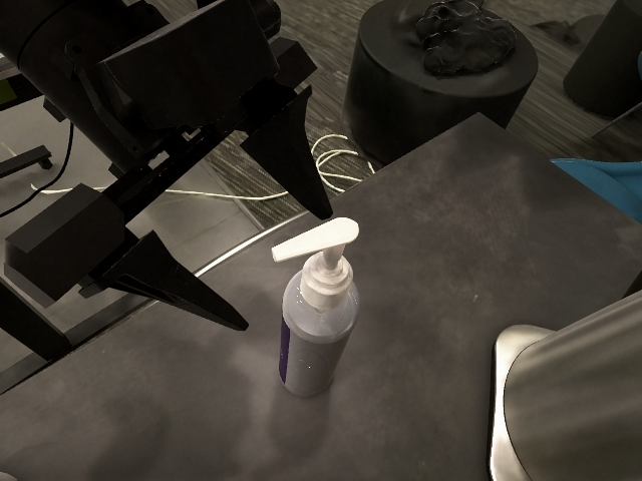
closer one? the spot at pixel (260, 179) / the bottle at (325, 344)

The bottle at (325, 344).

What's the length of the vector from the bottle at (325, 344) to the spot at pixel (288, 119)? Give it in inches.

~5.1 inches.

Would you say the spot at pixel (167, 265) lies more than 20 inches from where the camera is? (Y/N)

N.

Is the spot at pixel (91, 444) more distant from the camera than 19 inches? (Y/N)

N.

